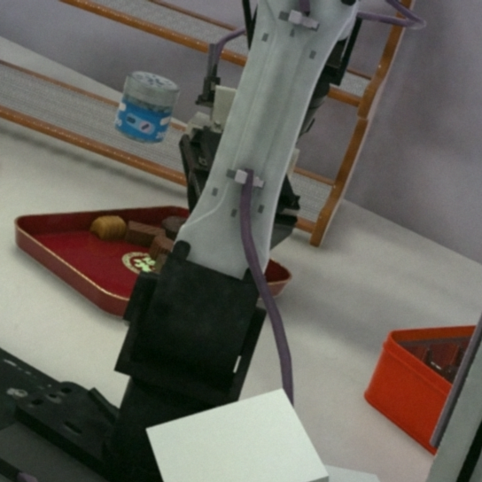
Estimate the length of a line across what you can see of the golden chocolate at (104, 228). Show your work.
True span ≈ 3.5 cm
Edges: (90, 228), (126, 228)
Apparent span = 126 - 90 = 36 px
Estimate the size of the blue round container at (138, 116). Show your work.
True span ≈ 5.9 cm
Edges: (117, 112), (168, 127)
Apparent span = sqrt((168 - 117)^2 + (127 - 112)^2) = 53 px
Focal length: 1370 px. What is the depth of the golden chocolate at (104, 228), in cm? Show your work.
Distance = focal length * true span / apparent span = 1370 * 3.5 / 36 = 133.2 cm
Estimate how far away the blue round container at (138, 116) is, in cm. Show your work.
Distance = focal length * true span / apparent span = 1370 * 5.9 / 53 = 152.5 cm
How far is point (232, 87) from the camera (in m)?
1.715
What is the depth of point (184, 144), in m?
1.239
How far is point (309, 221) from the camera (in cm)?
146.9
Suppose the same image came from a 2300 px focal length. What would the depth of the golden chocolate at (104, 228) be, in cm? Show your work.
Distance = focal length * true span / apparent span = 2300 * 3.5 / 36 = 223.6 cm
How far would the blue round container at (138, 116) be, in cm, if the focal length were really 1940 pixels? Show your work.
Distance = focal length * true span / apparent span = 1940 * 5.9 / 53 = 216.0 cm
